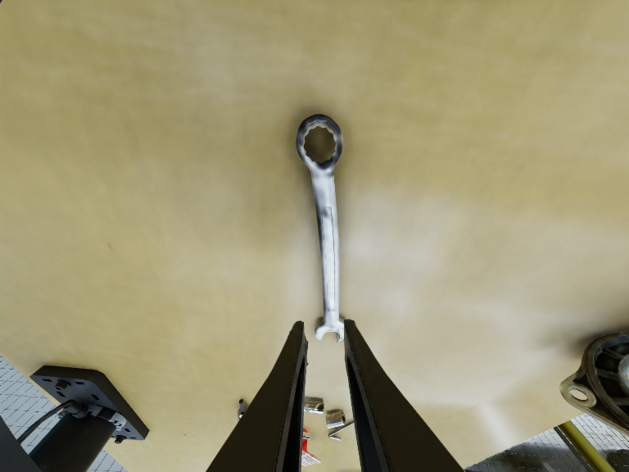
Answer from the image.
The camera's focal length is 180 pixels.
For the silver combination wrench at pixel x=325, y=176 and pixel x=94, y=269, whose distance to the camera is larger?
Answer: pixel x=94, y=269
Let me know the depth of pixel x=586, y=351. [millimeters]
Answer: approx. 159 mm
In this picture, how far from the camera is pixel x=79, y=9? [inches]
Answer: approx. 3.0 in
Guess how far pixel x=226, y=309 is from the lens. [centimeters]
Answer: approx. 15.9 cm
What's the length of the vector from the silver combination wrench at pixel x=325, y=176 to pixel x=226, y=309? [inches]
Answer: approx. 5.5 in
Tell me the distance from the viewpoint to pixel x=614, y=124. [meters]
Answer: approx. 0.089 m
